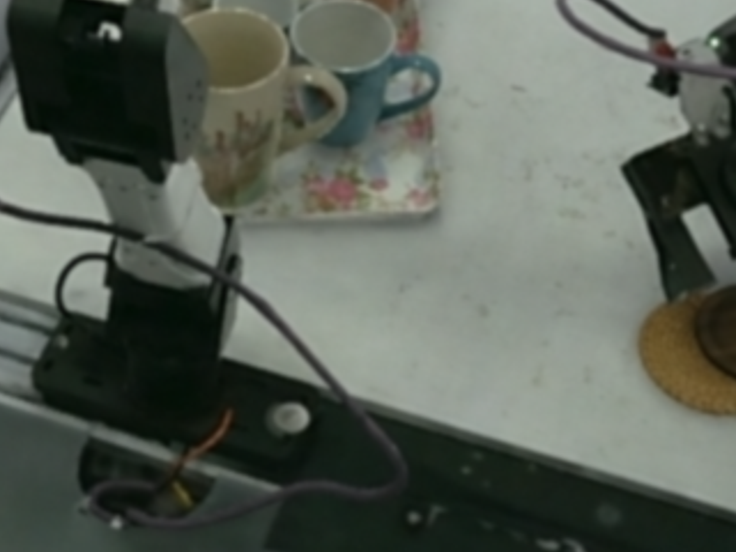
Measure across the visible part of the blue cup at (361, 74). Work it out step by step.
True span ≈ 10.9 cm
Endpoints: (319, 2), (387, 119)
Span in pixels = √((387 − 319)² + (119 − 2)²) = 135 px
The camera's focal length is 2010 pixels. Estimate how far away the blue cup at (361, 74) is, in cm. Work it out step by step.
Depth = focal length × true span / span in pixels = 2010 × 10.9 / 135 = 162.3 cm
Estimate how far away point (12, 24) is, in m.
1.070
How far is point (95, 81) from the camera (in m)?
1.112
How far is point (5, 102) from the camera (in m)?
1.696
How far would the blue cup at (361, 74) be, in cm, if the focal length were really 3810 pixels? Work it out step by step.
Depth = focal length × true span / span in pixels = 3810 × 10.9 / 135 = 307.6 cm
